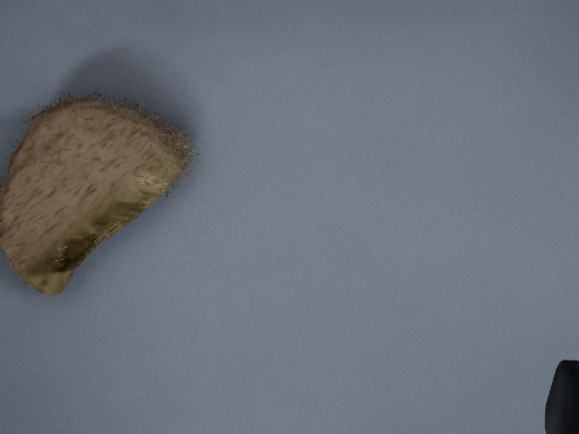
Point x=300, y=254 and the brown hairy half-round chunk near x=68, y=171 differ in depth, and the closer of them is the brown hairy half-round chunk near x=68, y=171.
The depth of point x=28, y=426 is 28.3 centimeters.
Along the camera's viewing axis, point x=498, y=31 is 29.9 centimeters out.
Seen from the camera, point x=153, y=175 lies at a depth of 25.9 centimeters.
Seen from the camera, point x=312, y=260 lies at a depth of 29.3 centimeters.
